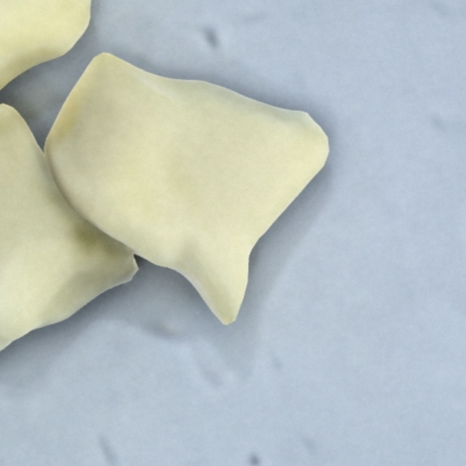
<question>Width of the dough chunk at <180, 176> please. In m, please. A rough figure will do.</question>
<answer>The span of the dough chunk at <180, 176> from edge to edge is 0.06 metres.</answer>
